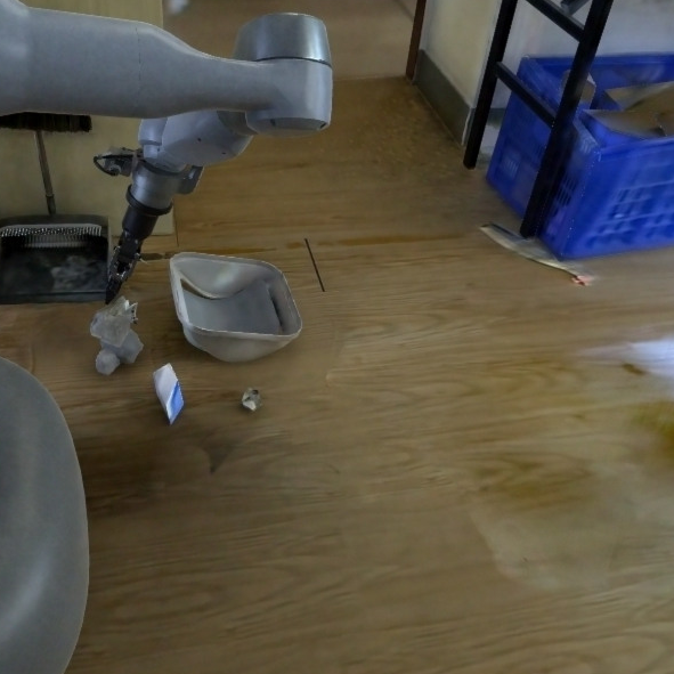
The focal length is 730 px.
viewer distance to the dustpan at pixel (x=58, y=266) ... 1567 mm
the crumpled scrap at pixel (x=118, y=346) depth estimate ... 1289 mm
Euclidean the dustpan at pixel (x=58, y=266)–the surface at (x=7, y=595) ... 941 mm
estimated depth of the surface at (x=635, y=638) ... 1079 mm
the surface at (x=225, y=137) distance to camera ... 857 mm
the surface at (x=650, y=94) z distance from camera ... 1861 mm
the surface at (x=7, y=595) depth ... 769 mm
